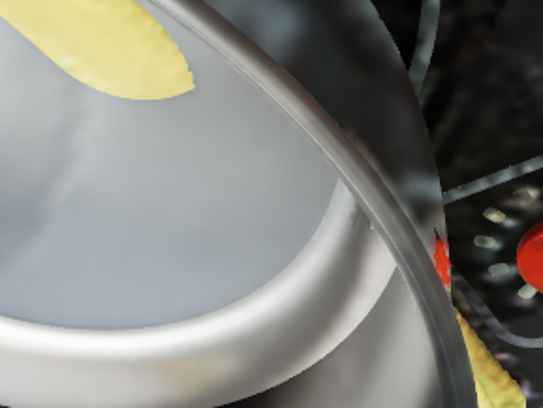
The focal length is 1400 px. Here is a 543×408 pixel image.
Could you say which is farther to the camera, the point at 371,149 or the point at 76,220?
the point at 76,220

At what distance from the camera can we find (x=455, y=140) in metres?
0.165

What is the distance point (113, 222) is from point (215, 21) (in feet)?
0.274

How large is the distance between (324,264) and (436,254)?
0.050m

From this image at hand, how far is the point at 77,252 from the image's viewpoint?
7.13 inches

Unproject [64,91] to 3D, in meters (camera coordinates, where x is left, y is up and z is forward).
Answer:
(0.024, 0.013, 0.163)

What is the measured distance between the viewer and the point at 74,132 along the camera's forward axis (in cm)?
16.7

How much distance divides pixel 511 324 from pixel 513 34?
4.6cm

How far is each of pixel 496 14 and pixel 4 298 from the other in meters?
0.079

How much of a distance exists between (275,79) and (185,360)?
0.313 ft

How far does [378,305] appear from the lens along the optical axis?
165mm

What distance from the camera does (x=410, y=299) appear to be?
15.7cm

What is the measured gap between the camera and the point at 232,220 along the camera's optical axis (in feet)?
0.564

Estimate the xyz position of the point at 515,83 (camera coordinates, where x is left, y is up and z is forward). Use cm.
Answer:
(-2.8, 1.4, 15.8)

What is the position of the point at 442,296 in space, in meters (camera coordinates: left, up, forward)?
(-0.013, -0.007, 0.109)

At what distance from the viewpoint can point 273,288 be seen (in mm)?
178

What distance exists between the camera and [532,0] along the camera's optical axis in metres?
0.150

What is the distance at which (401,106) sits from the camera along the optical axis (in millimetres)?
124

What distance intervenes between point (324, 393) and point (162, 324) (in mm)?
27
